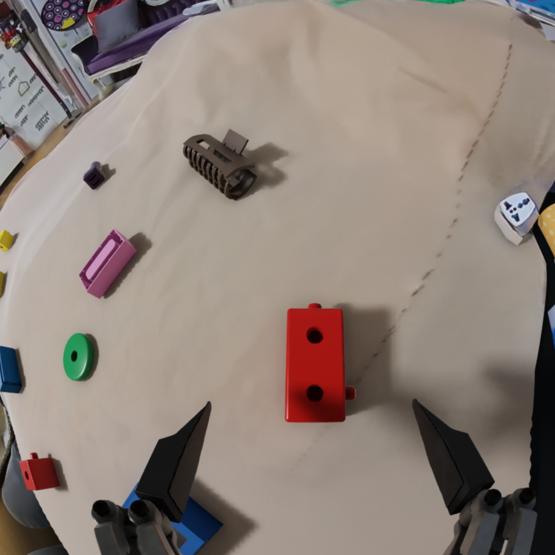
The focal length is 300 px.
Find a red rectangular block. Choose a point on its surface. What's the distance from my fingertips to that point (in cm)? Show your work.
Where the fingertips would meet: at (312, 398), depth ~ 13.5 cm
Red rectangular block: at (321, 345), depth ~ 17.2 cm
Ahead = object depth - fingertip depth = 17.2 - 13.5 = 3.7 cm
Right of the fingertips ~ 0.6 cm
Down from the fingertips ~ -1.7 cm
Distance = sqrt(ahead**2 + right**2 + down**2) = sqrt(3.7**2 + 0.6**2 + (-1.7)**2) = 4.1 cm
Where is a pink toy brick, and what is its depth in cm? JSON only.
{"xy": [108, 262], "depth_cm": 24.2}
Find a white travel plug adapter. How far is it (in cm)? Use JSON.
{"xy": [508, 212], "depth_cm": 23.9}
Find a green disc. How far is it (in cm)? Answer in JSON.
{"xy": [80, 358], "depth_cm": 22.0}
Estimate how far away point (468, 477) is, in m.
0.072
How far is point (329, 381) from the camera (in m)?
0.162
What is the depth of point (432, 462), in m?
0.096
